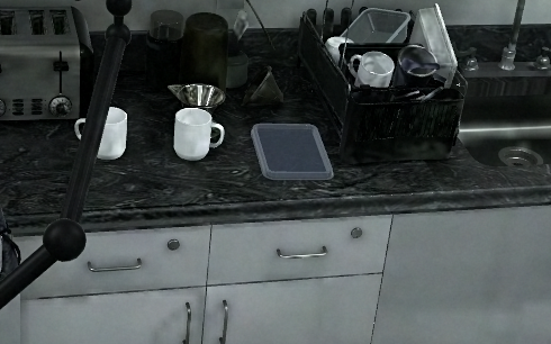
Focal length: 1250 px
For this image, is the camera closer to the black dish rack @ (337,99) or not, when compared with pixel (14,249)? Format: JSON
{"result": false}
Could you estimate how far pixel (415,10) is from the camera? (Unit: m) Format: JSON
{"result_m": 3.14}
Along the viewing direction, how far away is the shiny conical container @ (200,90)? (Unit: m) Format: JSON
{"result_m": 2.81}
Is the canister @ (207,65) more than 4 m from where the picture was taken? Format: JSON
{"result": false}
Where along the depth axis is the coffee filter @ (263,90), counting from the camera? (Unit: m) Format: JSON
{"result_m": 2.85}
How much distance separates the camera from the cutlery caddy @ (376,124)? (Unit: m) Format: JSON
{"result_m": 2.76}
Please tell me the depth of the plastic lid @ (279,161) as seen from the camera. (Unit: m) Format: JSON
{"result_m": 2.72}
